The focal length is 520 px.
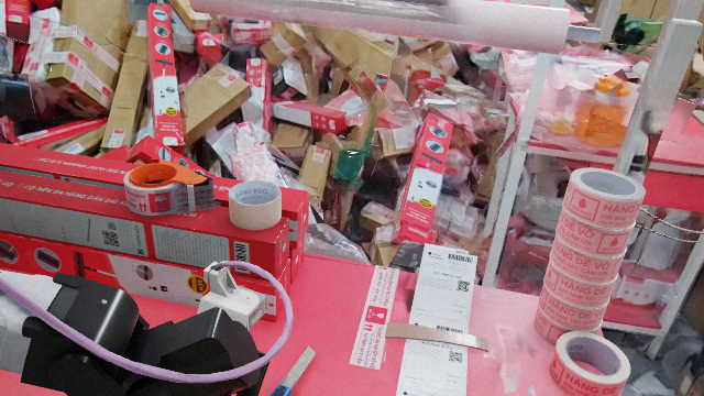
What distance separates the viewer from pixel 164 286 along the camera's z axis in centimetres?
89.3

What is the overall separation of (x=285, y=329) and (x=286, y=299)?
1.40 inches

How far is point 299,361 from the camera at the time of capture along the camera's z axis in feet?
2.601

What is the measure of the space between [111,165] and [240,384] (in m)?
0.722

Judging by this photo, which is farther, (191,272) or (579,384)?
(191,272)

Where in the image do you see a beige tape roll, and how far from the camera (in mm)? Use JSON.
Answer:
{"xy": [248, 212], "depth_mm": 823}

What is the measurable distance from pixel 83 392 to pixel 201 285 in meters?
0.479

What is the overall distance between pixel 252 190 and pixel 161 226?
15.9cm

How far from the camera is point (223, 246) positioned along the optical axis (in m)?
0.834

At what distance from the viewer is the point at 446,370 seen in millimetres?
812

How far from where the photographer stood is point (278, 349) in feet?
1.403

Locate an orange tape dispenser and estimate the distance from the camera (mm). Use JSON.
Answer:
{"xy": [167, 183], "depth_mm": 850}

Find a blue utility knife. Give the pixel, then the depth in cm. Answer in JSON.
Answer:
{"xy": [289, 380], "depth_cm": 76.0}

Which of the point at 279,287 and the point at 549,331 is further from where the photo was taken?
the point at 549,331

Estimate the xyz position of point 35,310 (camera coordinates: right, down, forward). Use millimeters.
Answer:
(-230, 82, 377)

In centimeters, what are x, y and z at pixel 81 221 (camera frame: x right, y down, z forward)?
(-45.4, 4.0, 86.9)

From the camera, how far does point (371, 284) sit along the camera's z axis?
0.988 metres

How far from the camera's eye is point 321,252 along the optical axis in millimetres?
1055

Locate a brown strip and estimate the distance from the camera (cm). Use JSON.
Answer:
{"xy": [438, 337], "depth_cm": 86.7}

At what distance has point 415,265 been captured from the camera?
3.728 ft

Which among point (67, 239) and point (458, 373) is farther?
point (67, 239)
